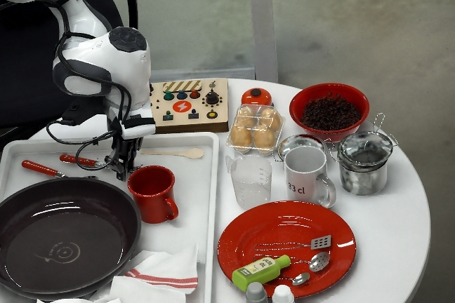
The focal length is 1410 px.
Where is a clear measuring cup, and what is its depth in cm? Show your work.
Pixel: (252, 174)
Edges: (245, 155), (261, 204)
Apparent span = sqrt((261 - 245)^2 + (204 - 155)^2) = 52 px
Real span: about 10.0 cm
Depth = focal length * real span / apparent span = 1410 * 10.0 / 52 = 271.2 cm
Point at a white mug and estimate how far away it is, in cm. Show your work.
Pixel: (309, 170)
Edges: (285, 179), (327, 176)
Apparent span = sqrt((327 - 285)^2 + (179 - 176)^2) = 42 px
Real span: about 8.5 cm
Depth = focal length * real span / apparent span = 1410 * 8.5 / 42 = 285.4 cm
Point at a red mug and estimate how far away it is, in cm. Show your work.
Pixel: (153, 181)
Edges: (149, 165), (155, 223)
Apparent span = sqrt((155 - 149)^2 + (223 - 165)^2) = 58 px
Real span: about 11.4 cm
Depth = focal length * real span / apparent span = 1410 * 11.4 / 58 = 277.1 cm
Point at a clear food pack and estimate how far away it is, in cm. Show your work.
Pixel: (244, 137)
Edges: (233, 121), (280, 137)
Apparent span = sqrt((280 - 233)^2 + (137 - 121)^2) = 50 px
Real span: about 10.1 cm
Depth = focal length * real span / apparent span = 1410 * 10.1 / 50 = 284.8 cm
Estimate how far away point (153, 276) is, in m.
2.595
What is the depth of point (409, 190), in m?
2.745
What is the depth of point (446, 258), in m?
3.607
